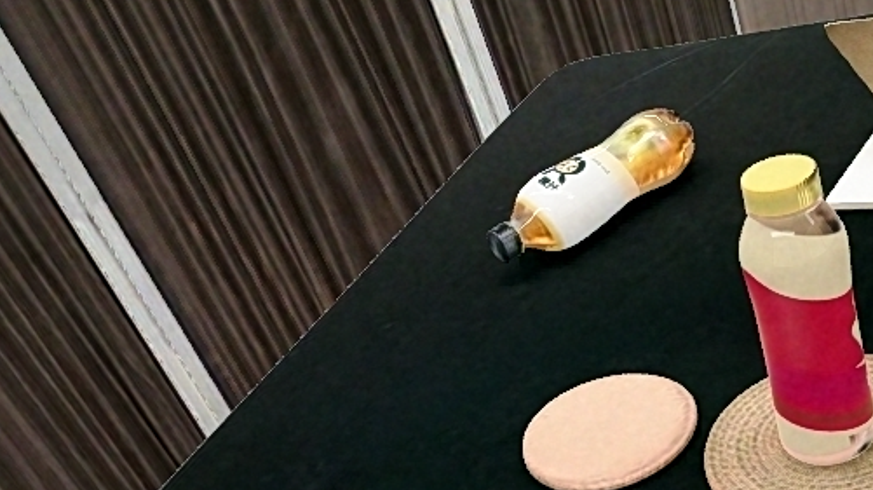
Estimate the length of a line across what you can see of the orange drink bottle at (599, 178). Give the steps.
Actual size ≈ 5.8 cm
Edges: (583, 153), (619, 209)
Size in the image = √((619 − 583)² + (209 − 153)²) = 67 px
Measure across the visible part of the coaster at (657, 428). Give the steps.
Actual size ≈ 12.0 cm
Edges: (524, 461), (695, 404)
Size in the image = √((695 − 524)² + (461 − 404)²) = 180 px
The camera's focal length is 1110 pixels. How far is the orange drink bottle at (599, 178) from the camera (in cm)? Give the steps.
Depth = focal length × actual size ÷ size in the image = 1110 × 5.8 ÷ 67 = 96.1 cm
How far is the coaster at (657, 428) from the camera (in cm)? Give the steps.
Depth = focal length × actual size ÷ size in the image = 1110 × 12.0 ÷ 180 = 74.0 cm
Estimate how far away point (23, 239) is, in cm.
134.4
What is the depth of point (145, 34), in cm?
136.8
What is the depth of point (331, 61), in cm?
146.4
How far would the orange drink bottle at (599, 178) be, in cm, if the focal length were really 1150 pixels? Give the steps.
Depth = focal length × actual size ÷ size in the image = 1150 × 5.8 ÷ 67 = 99.6 cm
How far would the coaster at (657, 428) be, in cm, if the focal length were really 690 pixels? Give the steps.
Depth = focal length × actual size ÷ size in the image = 690 × 12.0 ÷ 180 = 46.0 cm
